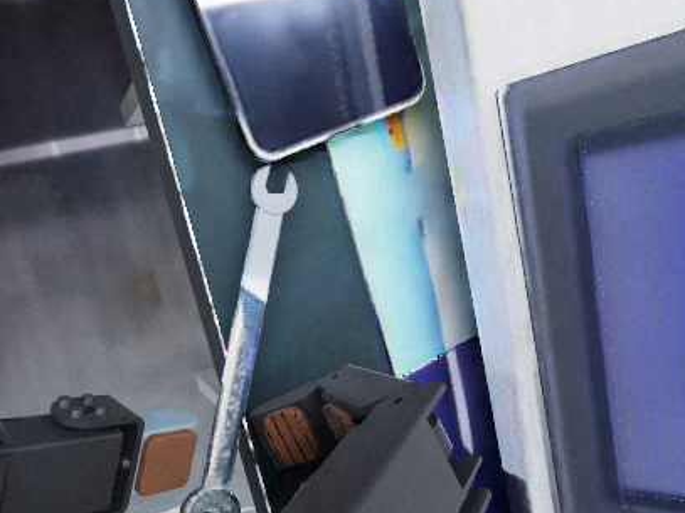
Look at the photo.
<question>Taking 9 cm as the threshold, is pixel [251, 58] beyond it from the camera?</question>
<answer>yes</answer>
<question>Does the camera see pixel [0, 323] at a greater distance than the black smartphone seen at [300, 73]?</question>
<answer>yes</answer>
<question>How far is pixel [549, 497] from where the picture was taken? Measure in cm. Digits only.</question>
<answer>18.0</answer>
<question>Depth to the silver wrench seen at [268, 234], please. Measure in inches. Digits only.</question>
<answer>6.9</answer>
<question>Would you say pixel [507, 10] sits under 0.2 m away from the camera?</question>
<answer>yes</answer>
